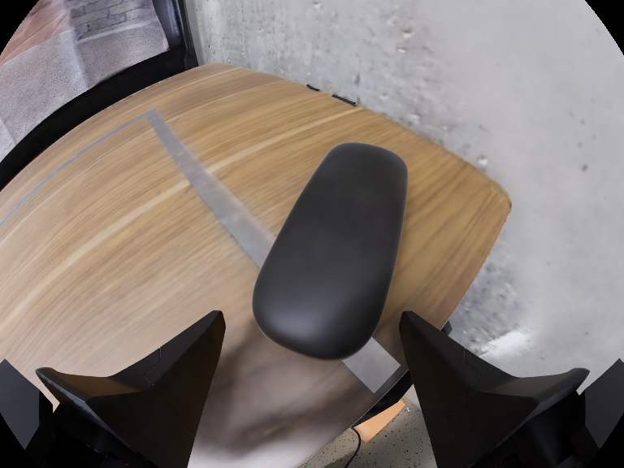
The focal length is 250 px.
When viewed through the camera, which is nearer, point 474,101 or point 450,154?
point 474,101

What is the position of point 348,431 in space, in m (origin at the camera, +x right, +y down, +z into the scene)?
(0.136, 0.726, 0.705)

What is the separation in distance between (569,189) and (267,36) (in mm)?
502

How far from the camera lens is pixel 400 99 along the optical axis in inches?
9.88

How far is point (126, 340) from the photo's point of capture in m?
0.115

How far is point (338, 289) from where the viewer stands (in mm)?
104

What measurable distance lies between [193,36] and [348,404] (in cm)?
96.5

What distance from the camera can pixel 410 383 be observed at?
0.133 meters

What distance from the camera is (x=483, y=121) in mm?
188

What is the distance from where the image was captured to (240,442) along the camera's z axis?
88 millimetres

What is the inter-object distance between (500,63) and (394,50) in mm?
121

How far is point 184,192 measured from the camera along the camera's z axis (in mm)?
194

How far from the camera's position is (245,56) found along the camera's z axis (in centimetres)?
43.6

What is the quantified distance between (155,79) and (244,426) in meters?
0.712

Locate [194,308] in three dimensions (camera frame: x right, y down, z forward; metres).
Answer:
(-0.070, 0.044, 0.132)

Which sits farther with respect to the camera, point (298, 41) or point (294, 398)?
point (298, 41)

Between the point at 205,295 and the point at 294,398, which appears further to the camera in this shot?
the point at 205,295
